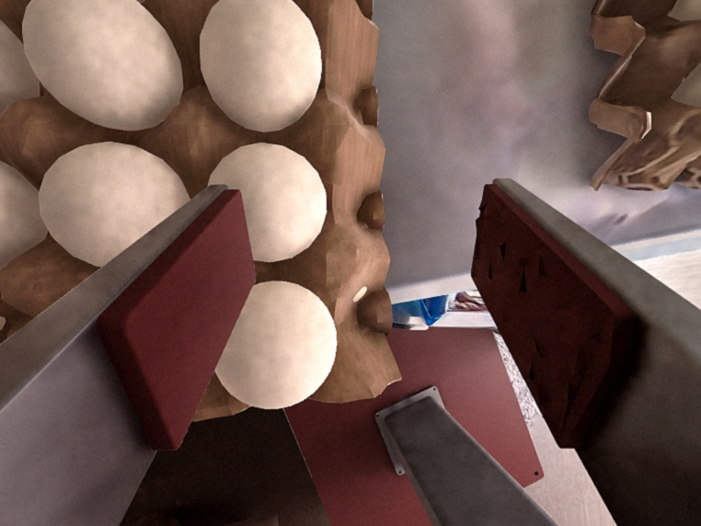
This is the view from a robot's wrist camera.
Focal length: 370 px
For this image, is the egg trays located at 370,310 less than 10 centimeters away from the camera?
no
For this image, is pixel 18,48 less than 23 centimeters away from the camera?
yes
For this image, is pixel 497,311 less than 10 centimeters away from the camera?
yes
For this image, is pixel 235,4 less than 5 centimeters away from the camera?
no
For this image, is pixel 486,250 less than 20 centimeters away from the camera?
yes
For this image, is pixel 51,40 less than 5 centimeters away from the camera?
no
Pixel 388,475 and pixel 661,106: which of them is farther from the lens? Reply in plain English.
Pixel 388,475 is further.
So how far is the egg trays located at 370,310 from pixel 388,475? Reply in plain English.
Just about 94.4 centimeters.
